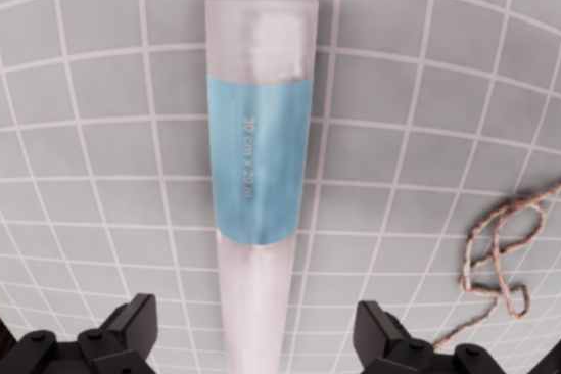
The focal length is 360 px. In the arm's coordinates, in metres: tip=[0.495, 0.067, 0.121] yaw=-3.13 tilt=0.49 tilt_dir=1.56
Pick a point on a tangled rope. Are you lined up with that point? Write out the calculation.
Tangled rope: at (509, 209)
Spot straight below the gripper: (258, 254)
Gap right in the picture ≈ 0.170 m
Gap up in the picture ≈ 0.010 m
Picture right, in the arm's axes = (cos(yaw), sin(yaw)) = (cos(-3.13), sin(-3.13)) = (-1.000, -0.012)
Picture up, in the arm's axes = (-sin(yaw), cos(yaw)) = (0.012, -1.000)
Move = gap right × picture right + gap up × picture up = 0.170 × (-1.000, -0.012) + 0.010 × (0.012, -1.000) = (-0.170, -0.012) m
Target = tip + move = (0.495, 0.067) + (-0.170, -0.012) = (0.325, 0.055) m
Distance to move = √((-0.170)² + (-0.012)²) = 0.170 m
Lined up (within 0.02 m)? 0.170 ≥ 0.02, so no
